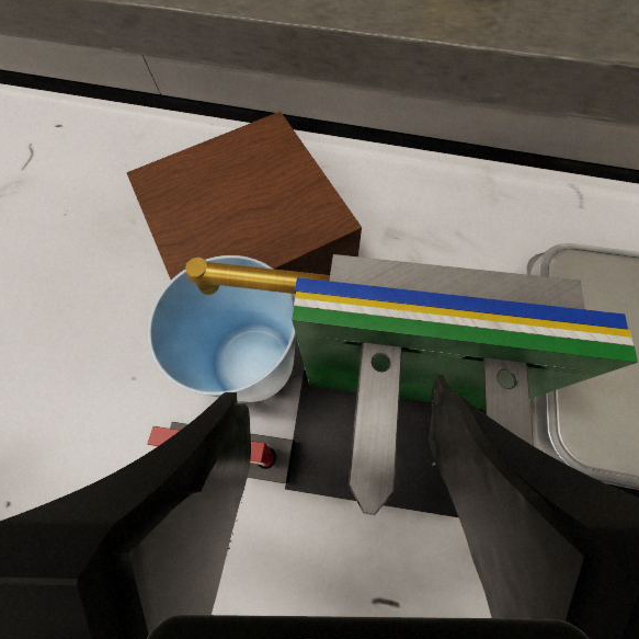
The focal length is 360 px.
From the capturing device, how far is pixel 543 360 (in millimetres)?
135

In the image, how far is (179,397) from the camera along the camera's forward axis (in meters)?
0.253

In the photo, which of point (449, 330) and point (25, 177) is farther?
point (25, 177)

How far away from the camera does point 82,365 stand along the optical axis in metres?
0.264

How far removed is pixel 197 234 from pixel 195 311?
2.47 inches

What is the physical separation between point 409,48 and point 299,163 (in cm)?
10.8

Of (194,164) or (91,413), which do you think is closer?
(91,413)

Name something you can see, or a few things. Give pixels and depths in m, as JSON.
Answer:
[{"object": "blue plate", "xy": [548, 315], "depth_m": 0.132}]

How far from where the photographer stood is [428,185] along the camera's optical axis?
12.37 inches

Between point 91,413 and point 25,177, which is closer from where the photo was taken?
point 91,413

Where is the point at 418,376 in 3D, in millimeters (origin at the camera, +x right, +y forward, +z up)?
(49, 183, -28)

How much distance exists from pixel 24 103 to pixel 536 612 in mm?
536

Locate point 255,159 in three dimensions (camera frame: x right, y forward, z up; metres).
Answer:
(-0.048, 0.272, 0.122)

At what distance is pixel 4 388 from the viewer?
0.259 metres

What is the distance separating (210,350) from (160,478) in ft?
0.598

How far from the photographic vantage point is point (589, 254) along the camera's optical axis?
0.792 feet

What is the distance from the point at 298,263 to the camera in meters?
0.247

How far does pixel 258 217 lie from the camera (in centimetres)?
25.3
